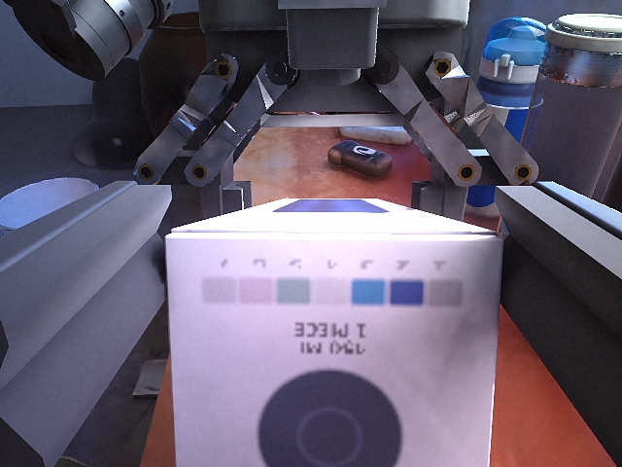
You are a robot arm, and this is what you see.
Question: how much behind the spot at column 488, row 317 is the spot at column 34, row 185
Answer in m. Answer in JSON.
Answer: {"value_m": 1.322}

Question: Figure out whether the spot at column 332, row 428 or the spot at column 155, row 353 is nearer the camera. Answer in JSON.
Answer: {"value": "spot at column 332, row 428"}

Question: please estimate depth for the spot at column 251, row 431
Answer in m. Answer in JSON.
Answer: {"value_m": 0.095}

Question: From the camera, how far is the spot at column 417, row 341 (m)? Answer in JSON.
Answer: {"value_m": 0.091}

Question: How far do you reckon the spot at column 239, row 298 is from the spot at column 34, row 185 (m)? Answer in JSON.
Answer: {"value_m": 1.585}

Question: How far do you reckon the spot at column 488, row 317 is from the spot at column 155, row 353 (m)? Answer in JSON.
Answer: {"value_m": 1.256}

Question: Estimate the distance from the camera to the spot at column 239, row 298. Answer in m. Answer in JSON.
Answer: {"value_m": 0.091}

